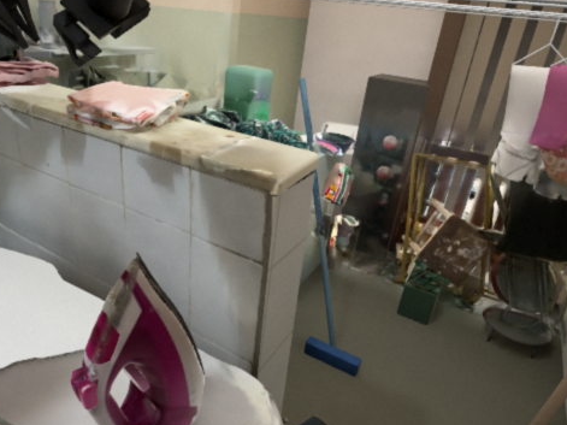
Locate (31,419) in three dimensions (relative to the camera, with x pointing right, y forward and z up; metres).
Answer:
(-0.355, 0.597, -0.292)

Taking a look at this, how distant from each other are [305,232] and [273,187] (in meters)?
0.199

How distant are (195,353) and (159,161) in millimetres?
353

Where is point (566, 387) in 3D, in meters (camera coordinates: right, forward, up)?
(1.001, 1.648, -0.621)

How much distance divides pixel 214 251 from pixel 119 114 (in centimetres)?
29.7

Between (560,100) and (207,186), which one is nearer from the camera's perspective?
(207,186)

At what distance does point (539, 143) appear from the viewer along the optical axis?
5.419ft

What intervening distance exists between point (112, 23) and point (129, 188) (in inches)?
13.03

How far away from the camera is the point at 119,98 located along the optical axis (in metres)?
0.827

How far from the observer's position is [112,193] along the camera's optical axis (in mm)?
851

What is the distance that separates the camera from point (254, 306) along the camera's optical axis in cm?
76.1

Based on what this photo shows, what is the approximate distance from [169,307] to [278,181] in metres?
0.247

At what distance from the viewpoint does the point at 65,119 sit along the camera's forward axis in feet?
2.770

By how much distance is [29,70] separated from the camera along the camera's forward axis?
1.050m

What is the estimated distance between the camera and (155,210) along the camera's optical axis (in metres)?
0.804

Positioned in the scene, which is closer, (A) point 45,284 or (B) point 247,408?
(B) point 247,408

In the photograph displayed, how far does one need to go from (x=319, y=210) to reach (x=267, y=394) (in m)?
1.251

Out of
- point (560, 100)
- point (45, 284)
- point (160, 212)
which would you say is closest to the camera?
point (160, 212)

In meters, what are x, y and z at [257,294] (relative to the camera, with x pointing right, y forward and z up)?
(-0.046, 0.749, -0.139)

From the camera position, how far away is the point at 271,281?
74.6 centimetres

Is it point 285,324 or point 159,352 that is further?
point 285,324

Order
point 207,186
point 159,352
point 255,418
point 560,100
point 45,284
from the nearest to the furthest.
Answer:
point 159,352 < point 255,418 < point 207,186 < point 45,284 < point 560,100

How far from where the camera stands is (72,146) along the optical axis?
2.835 ft
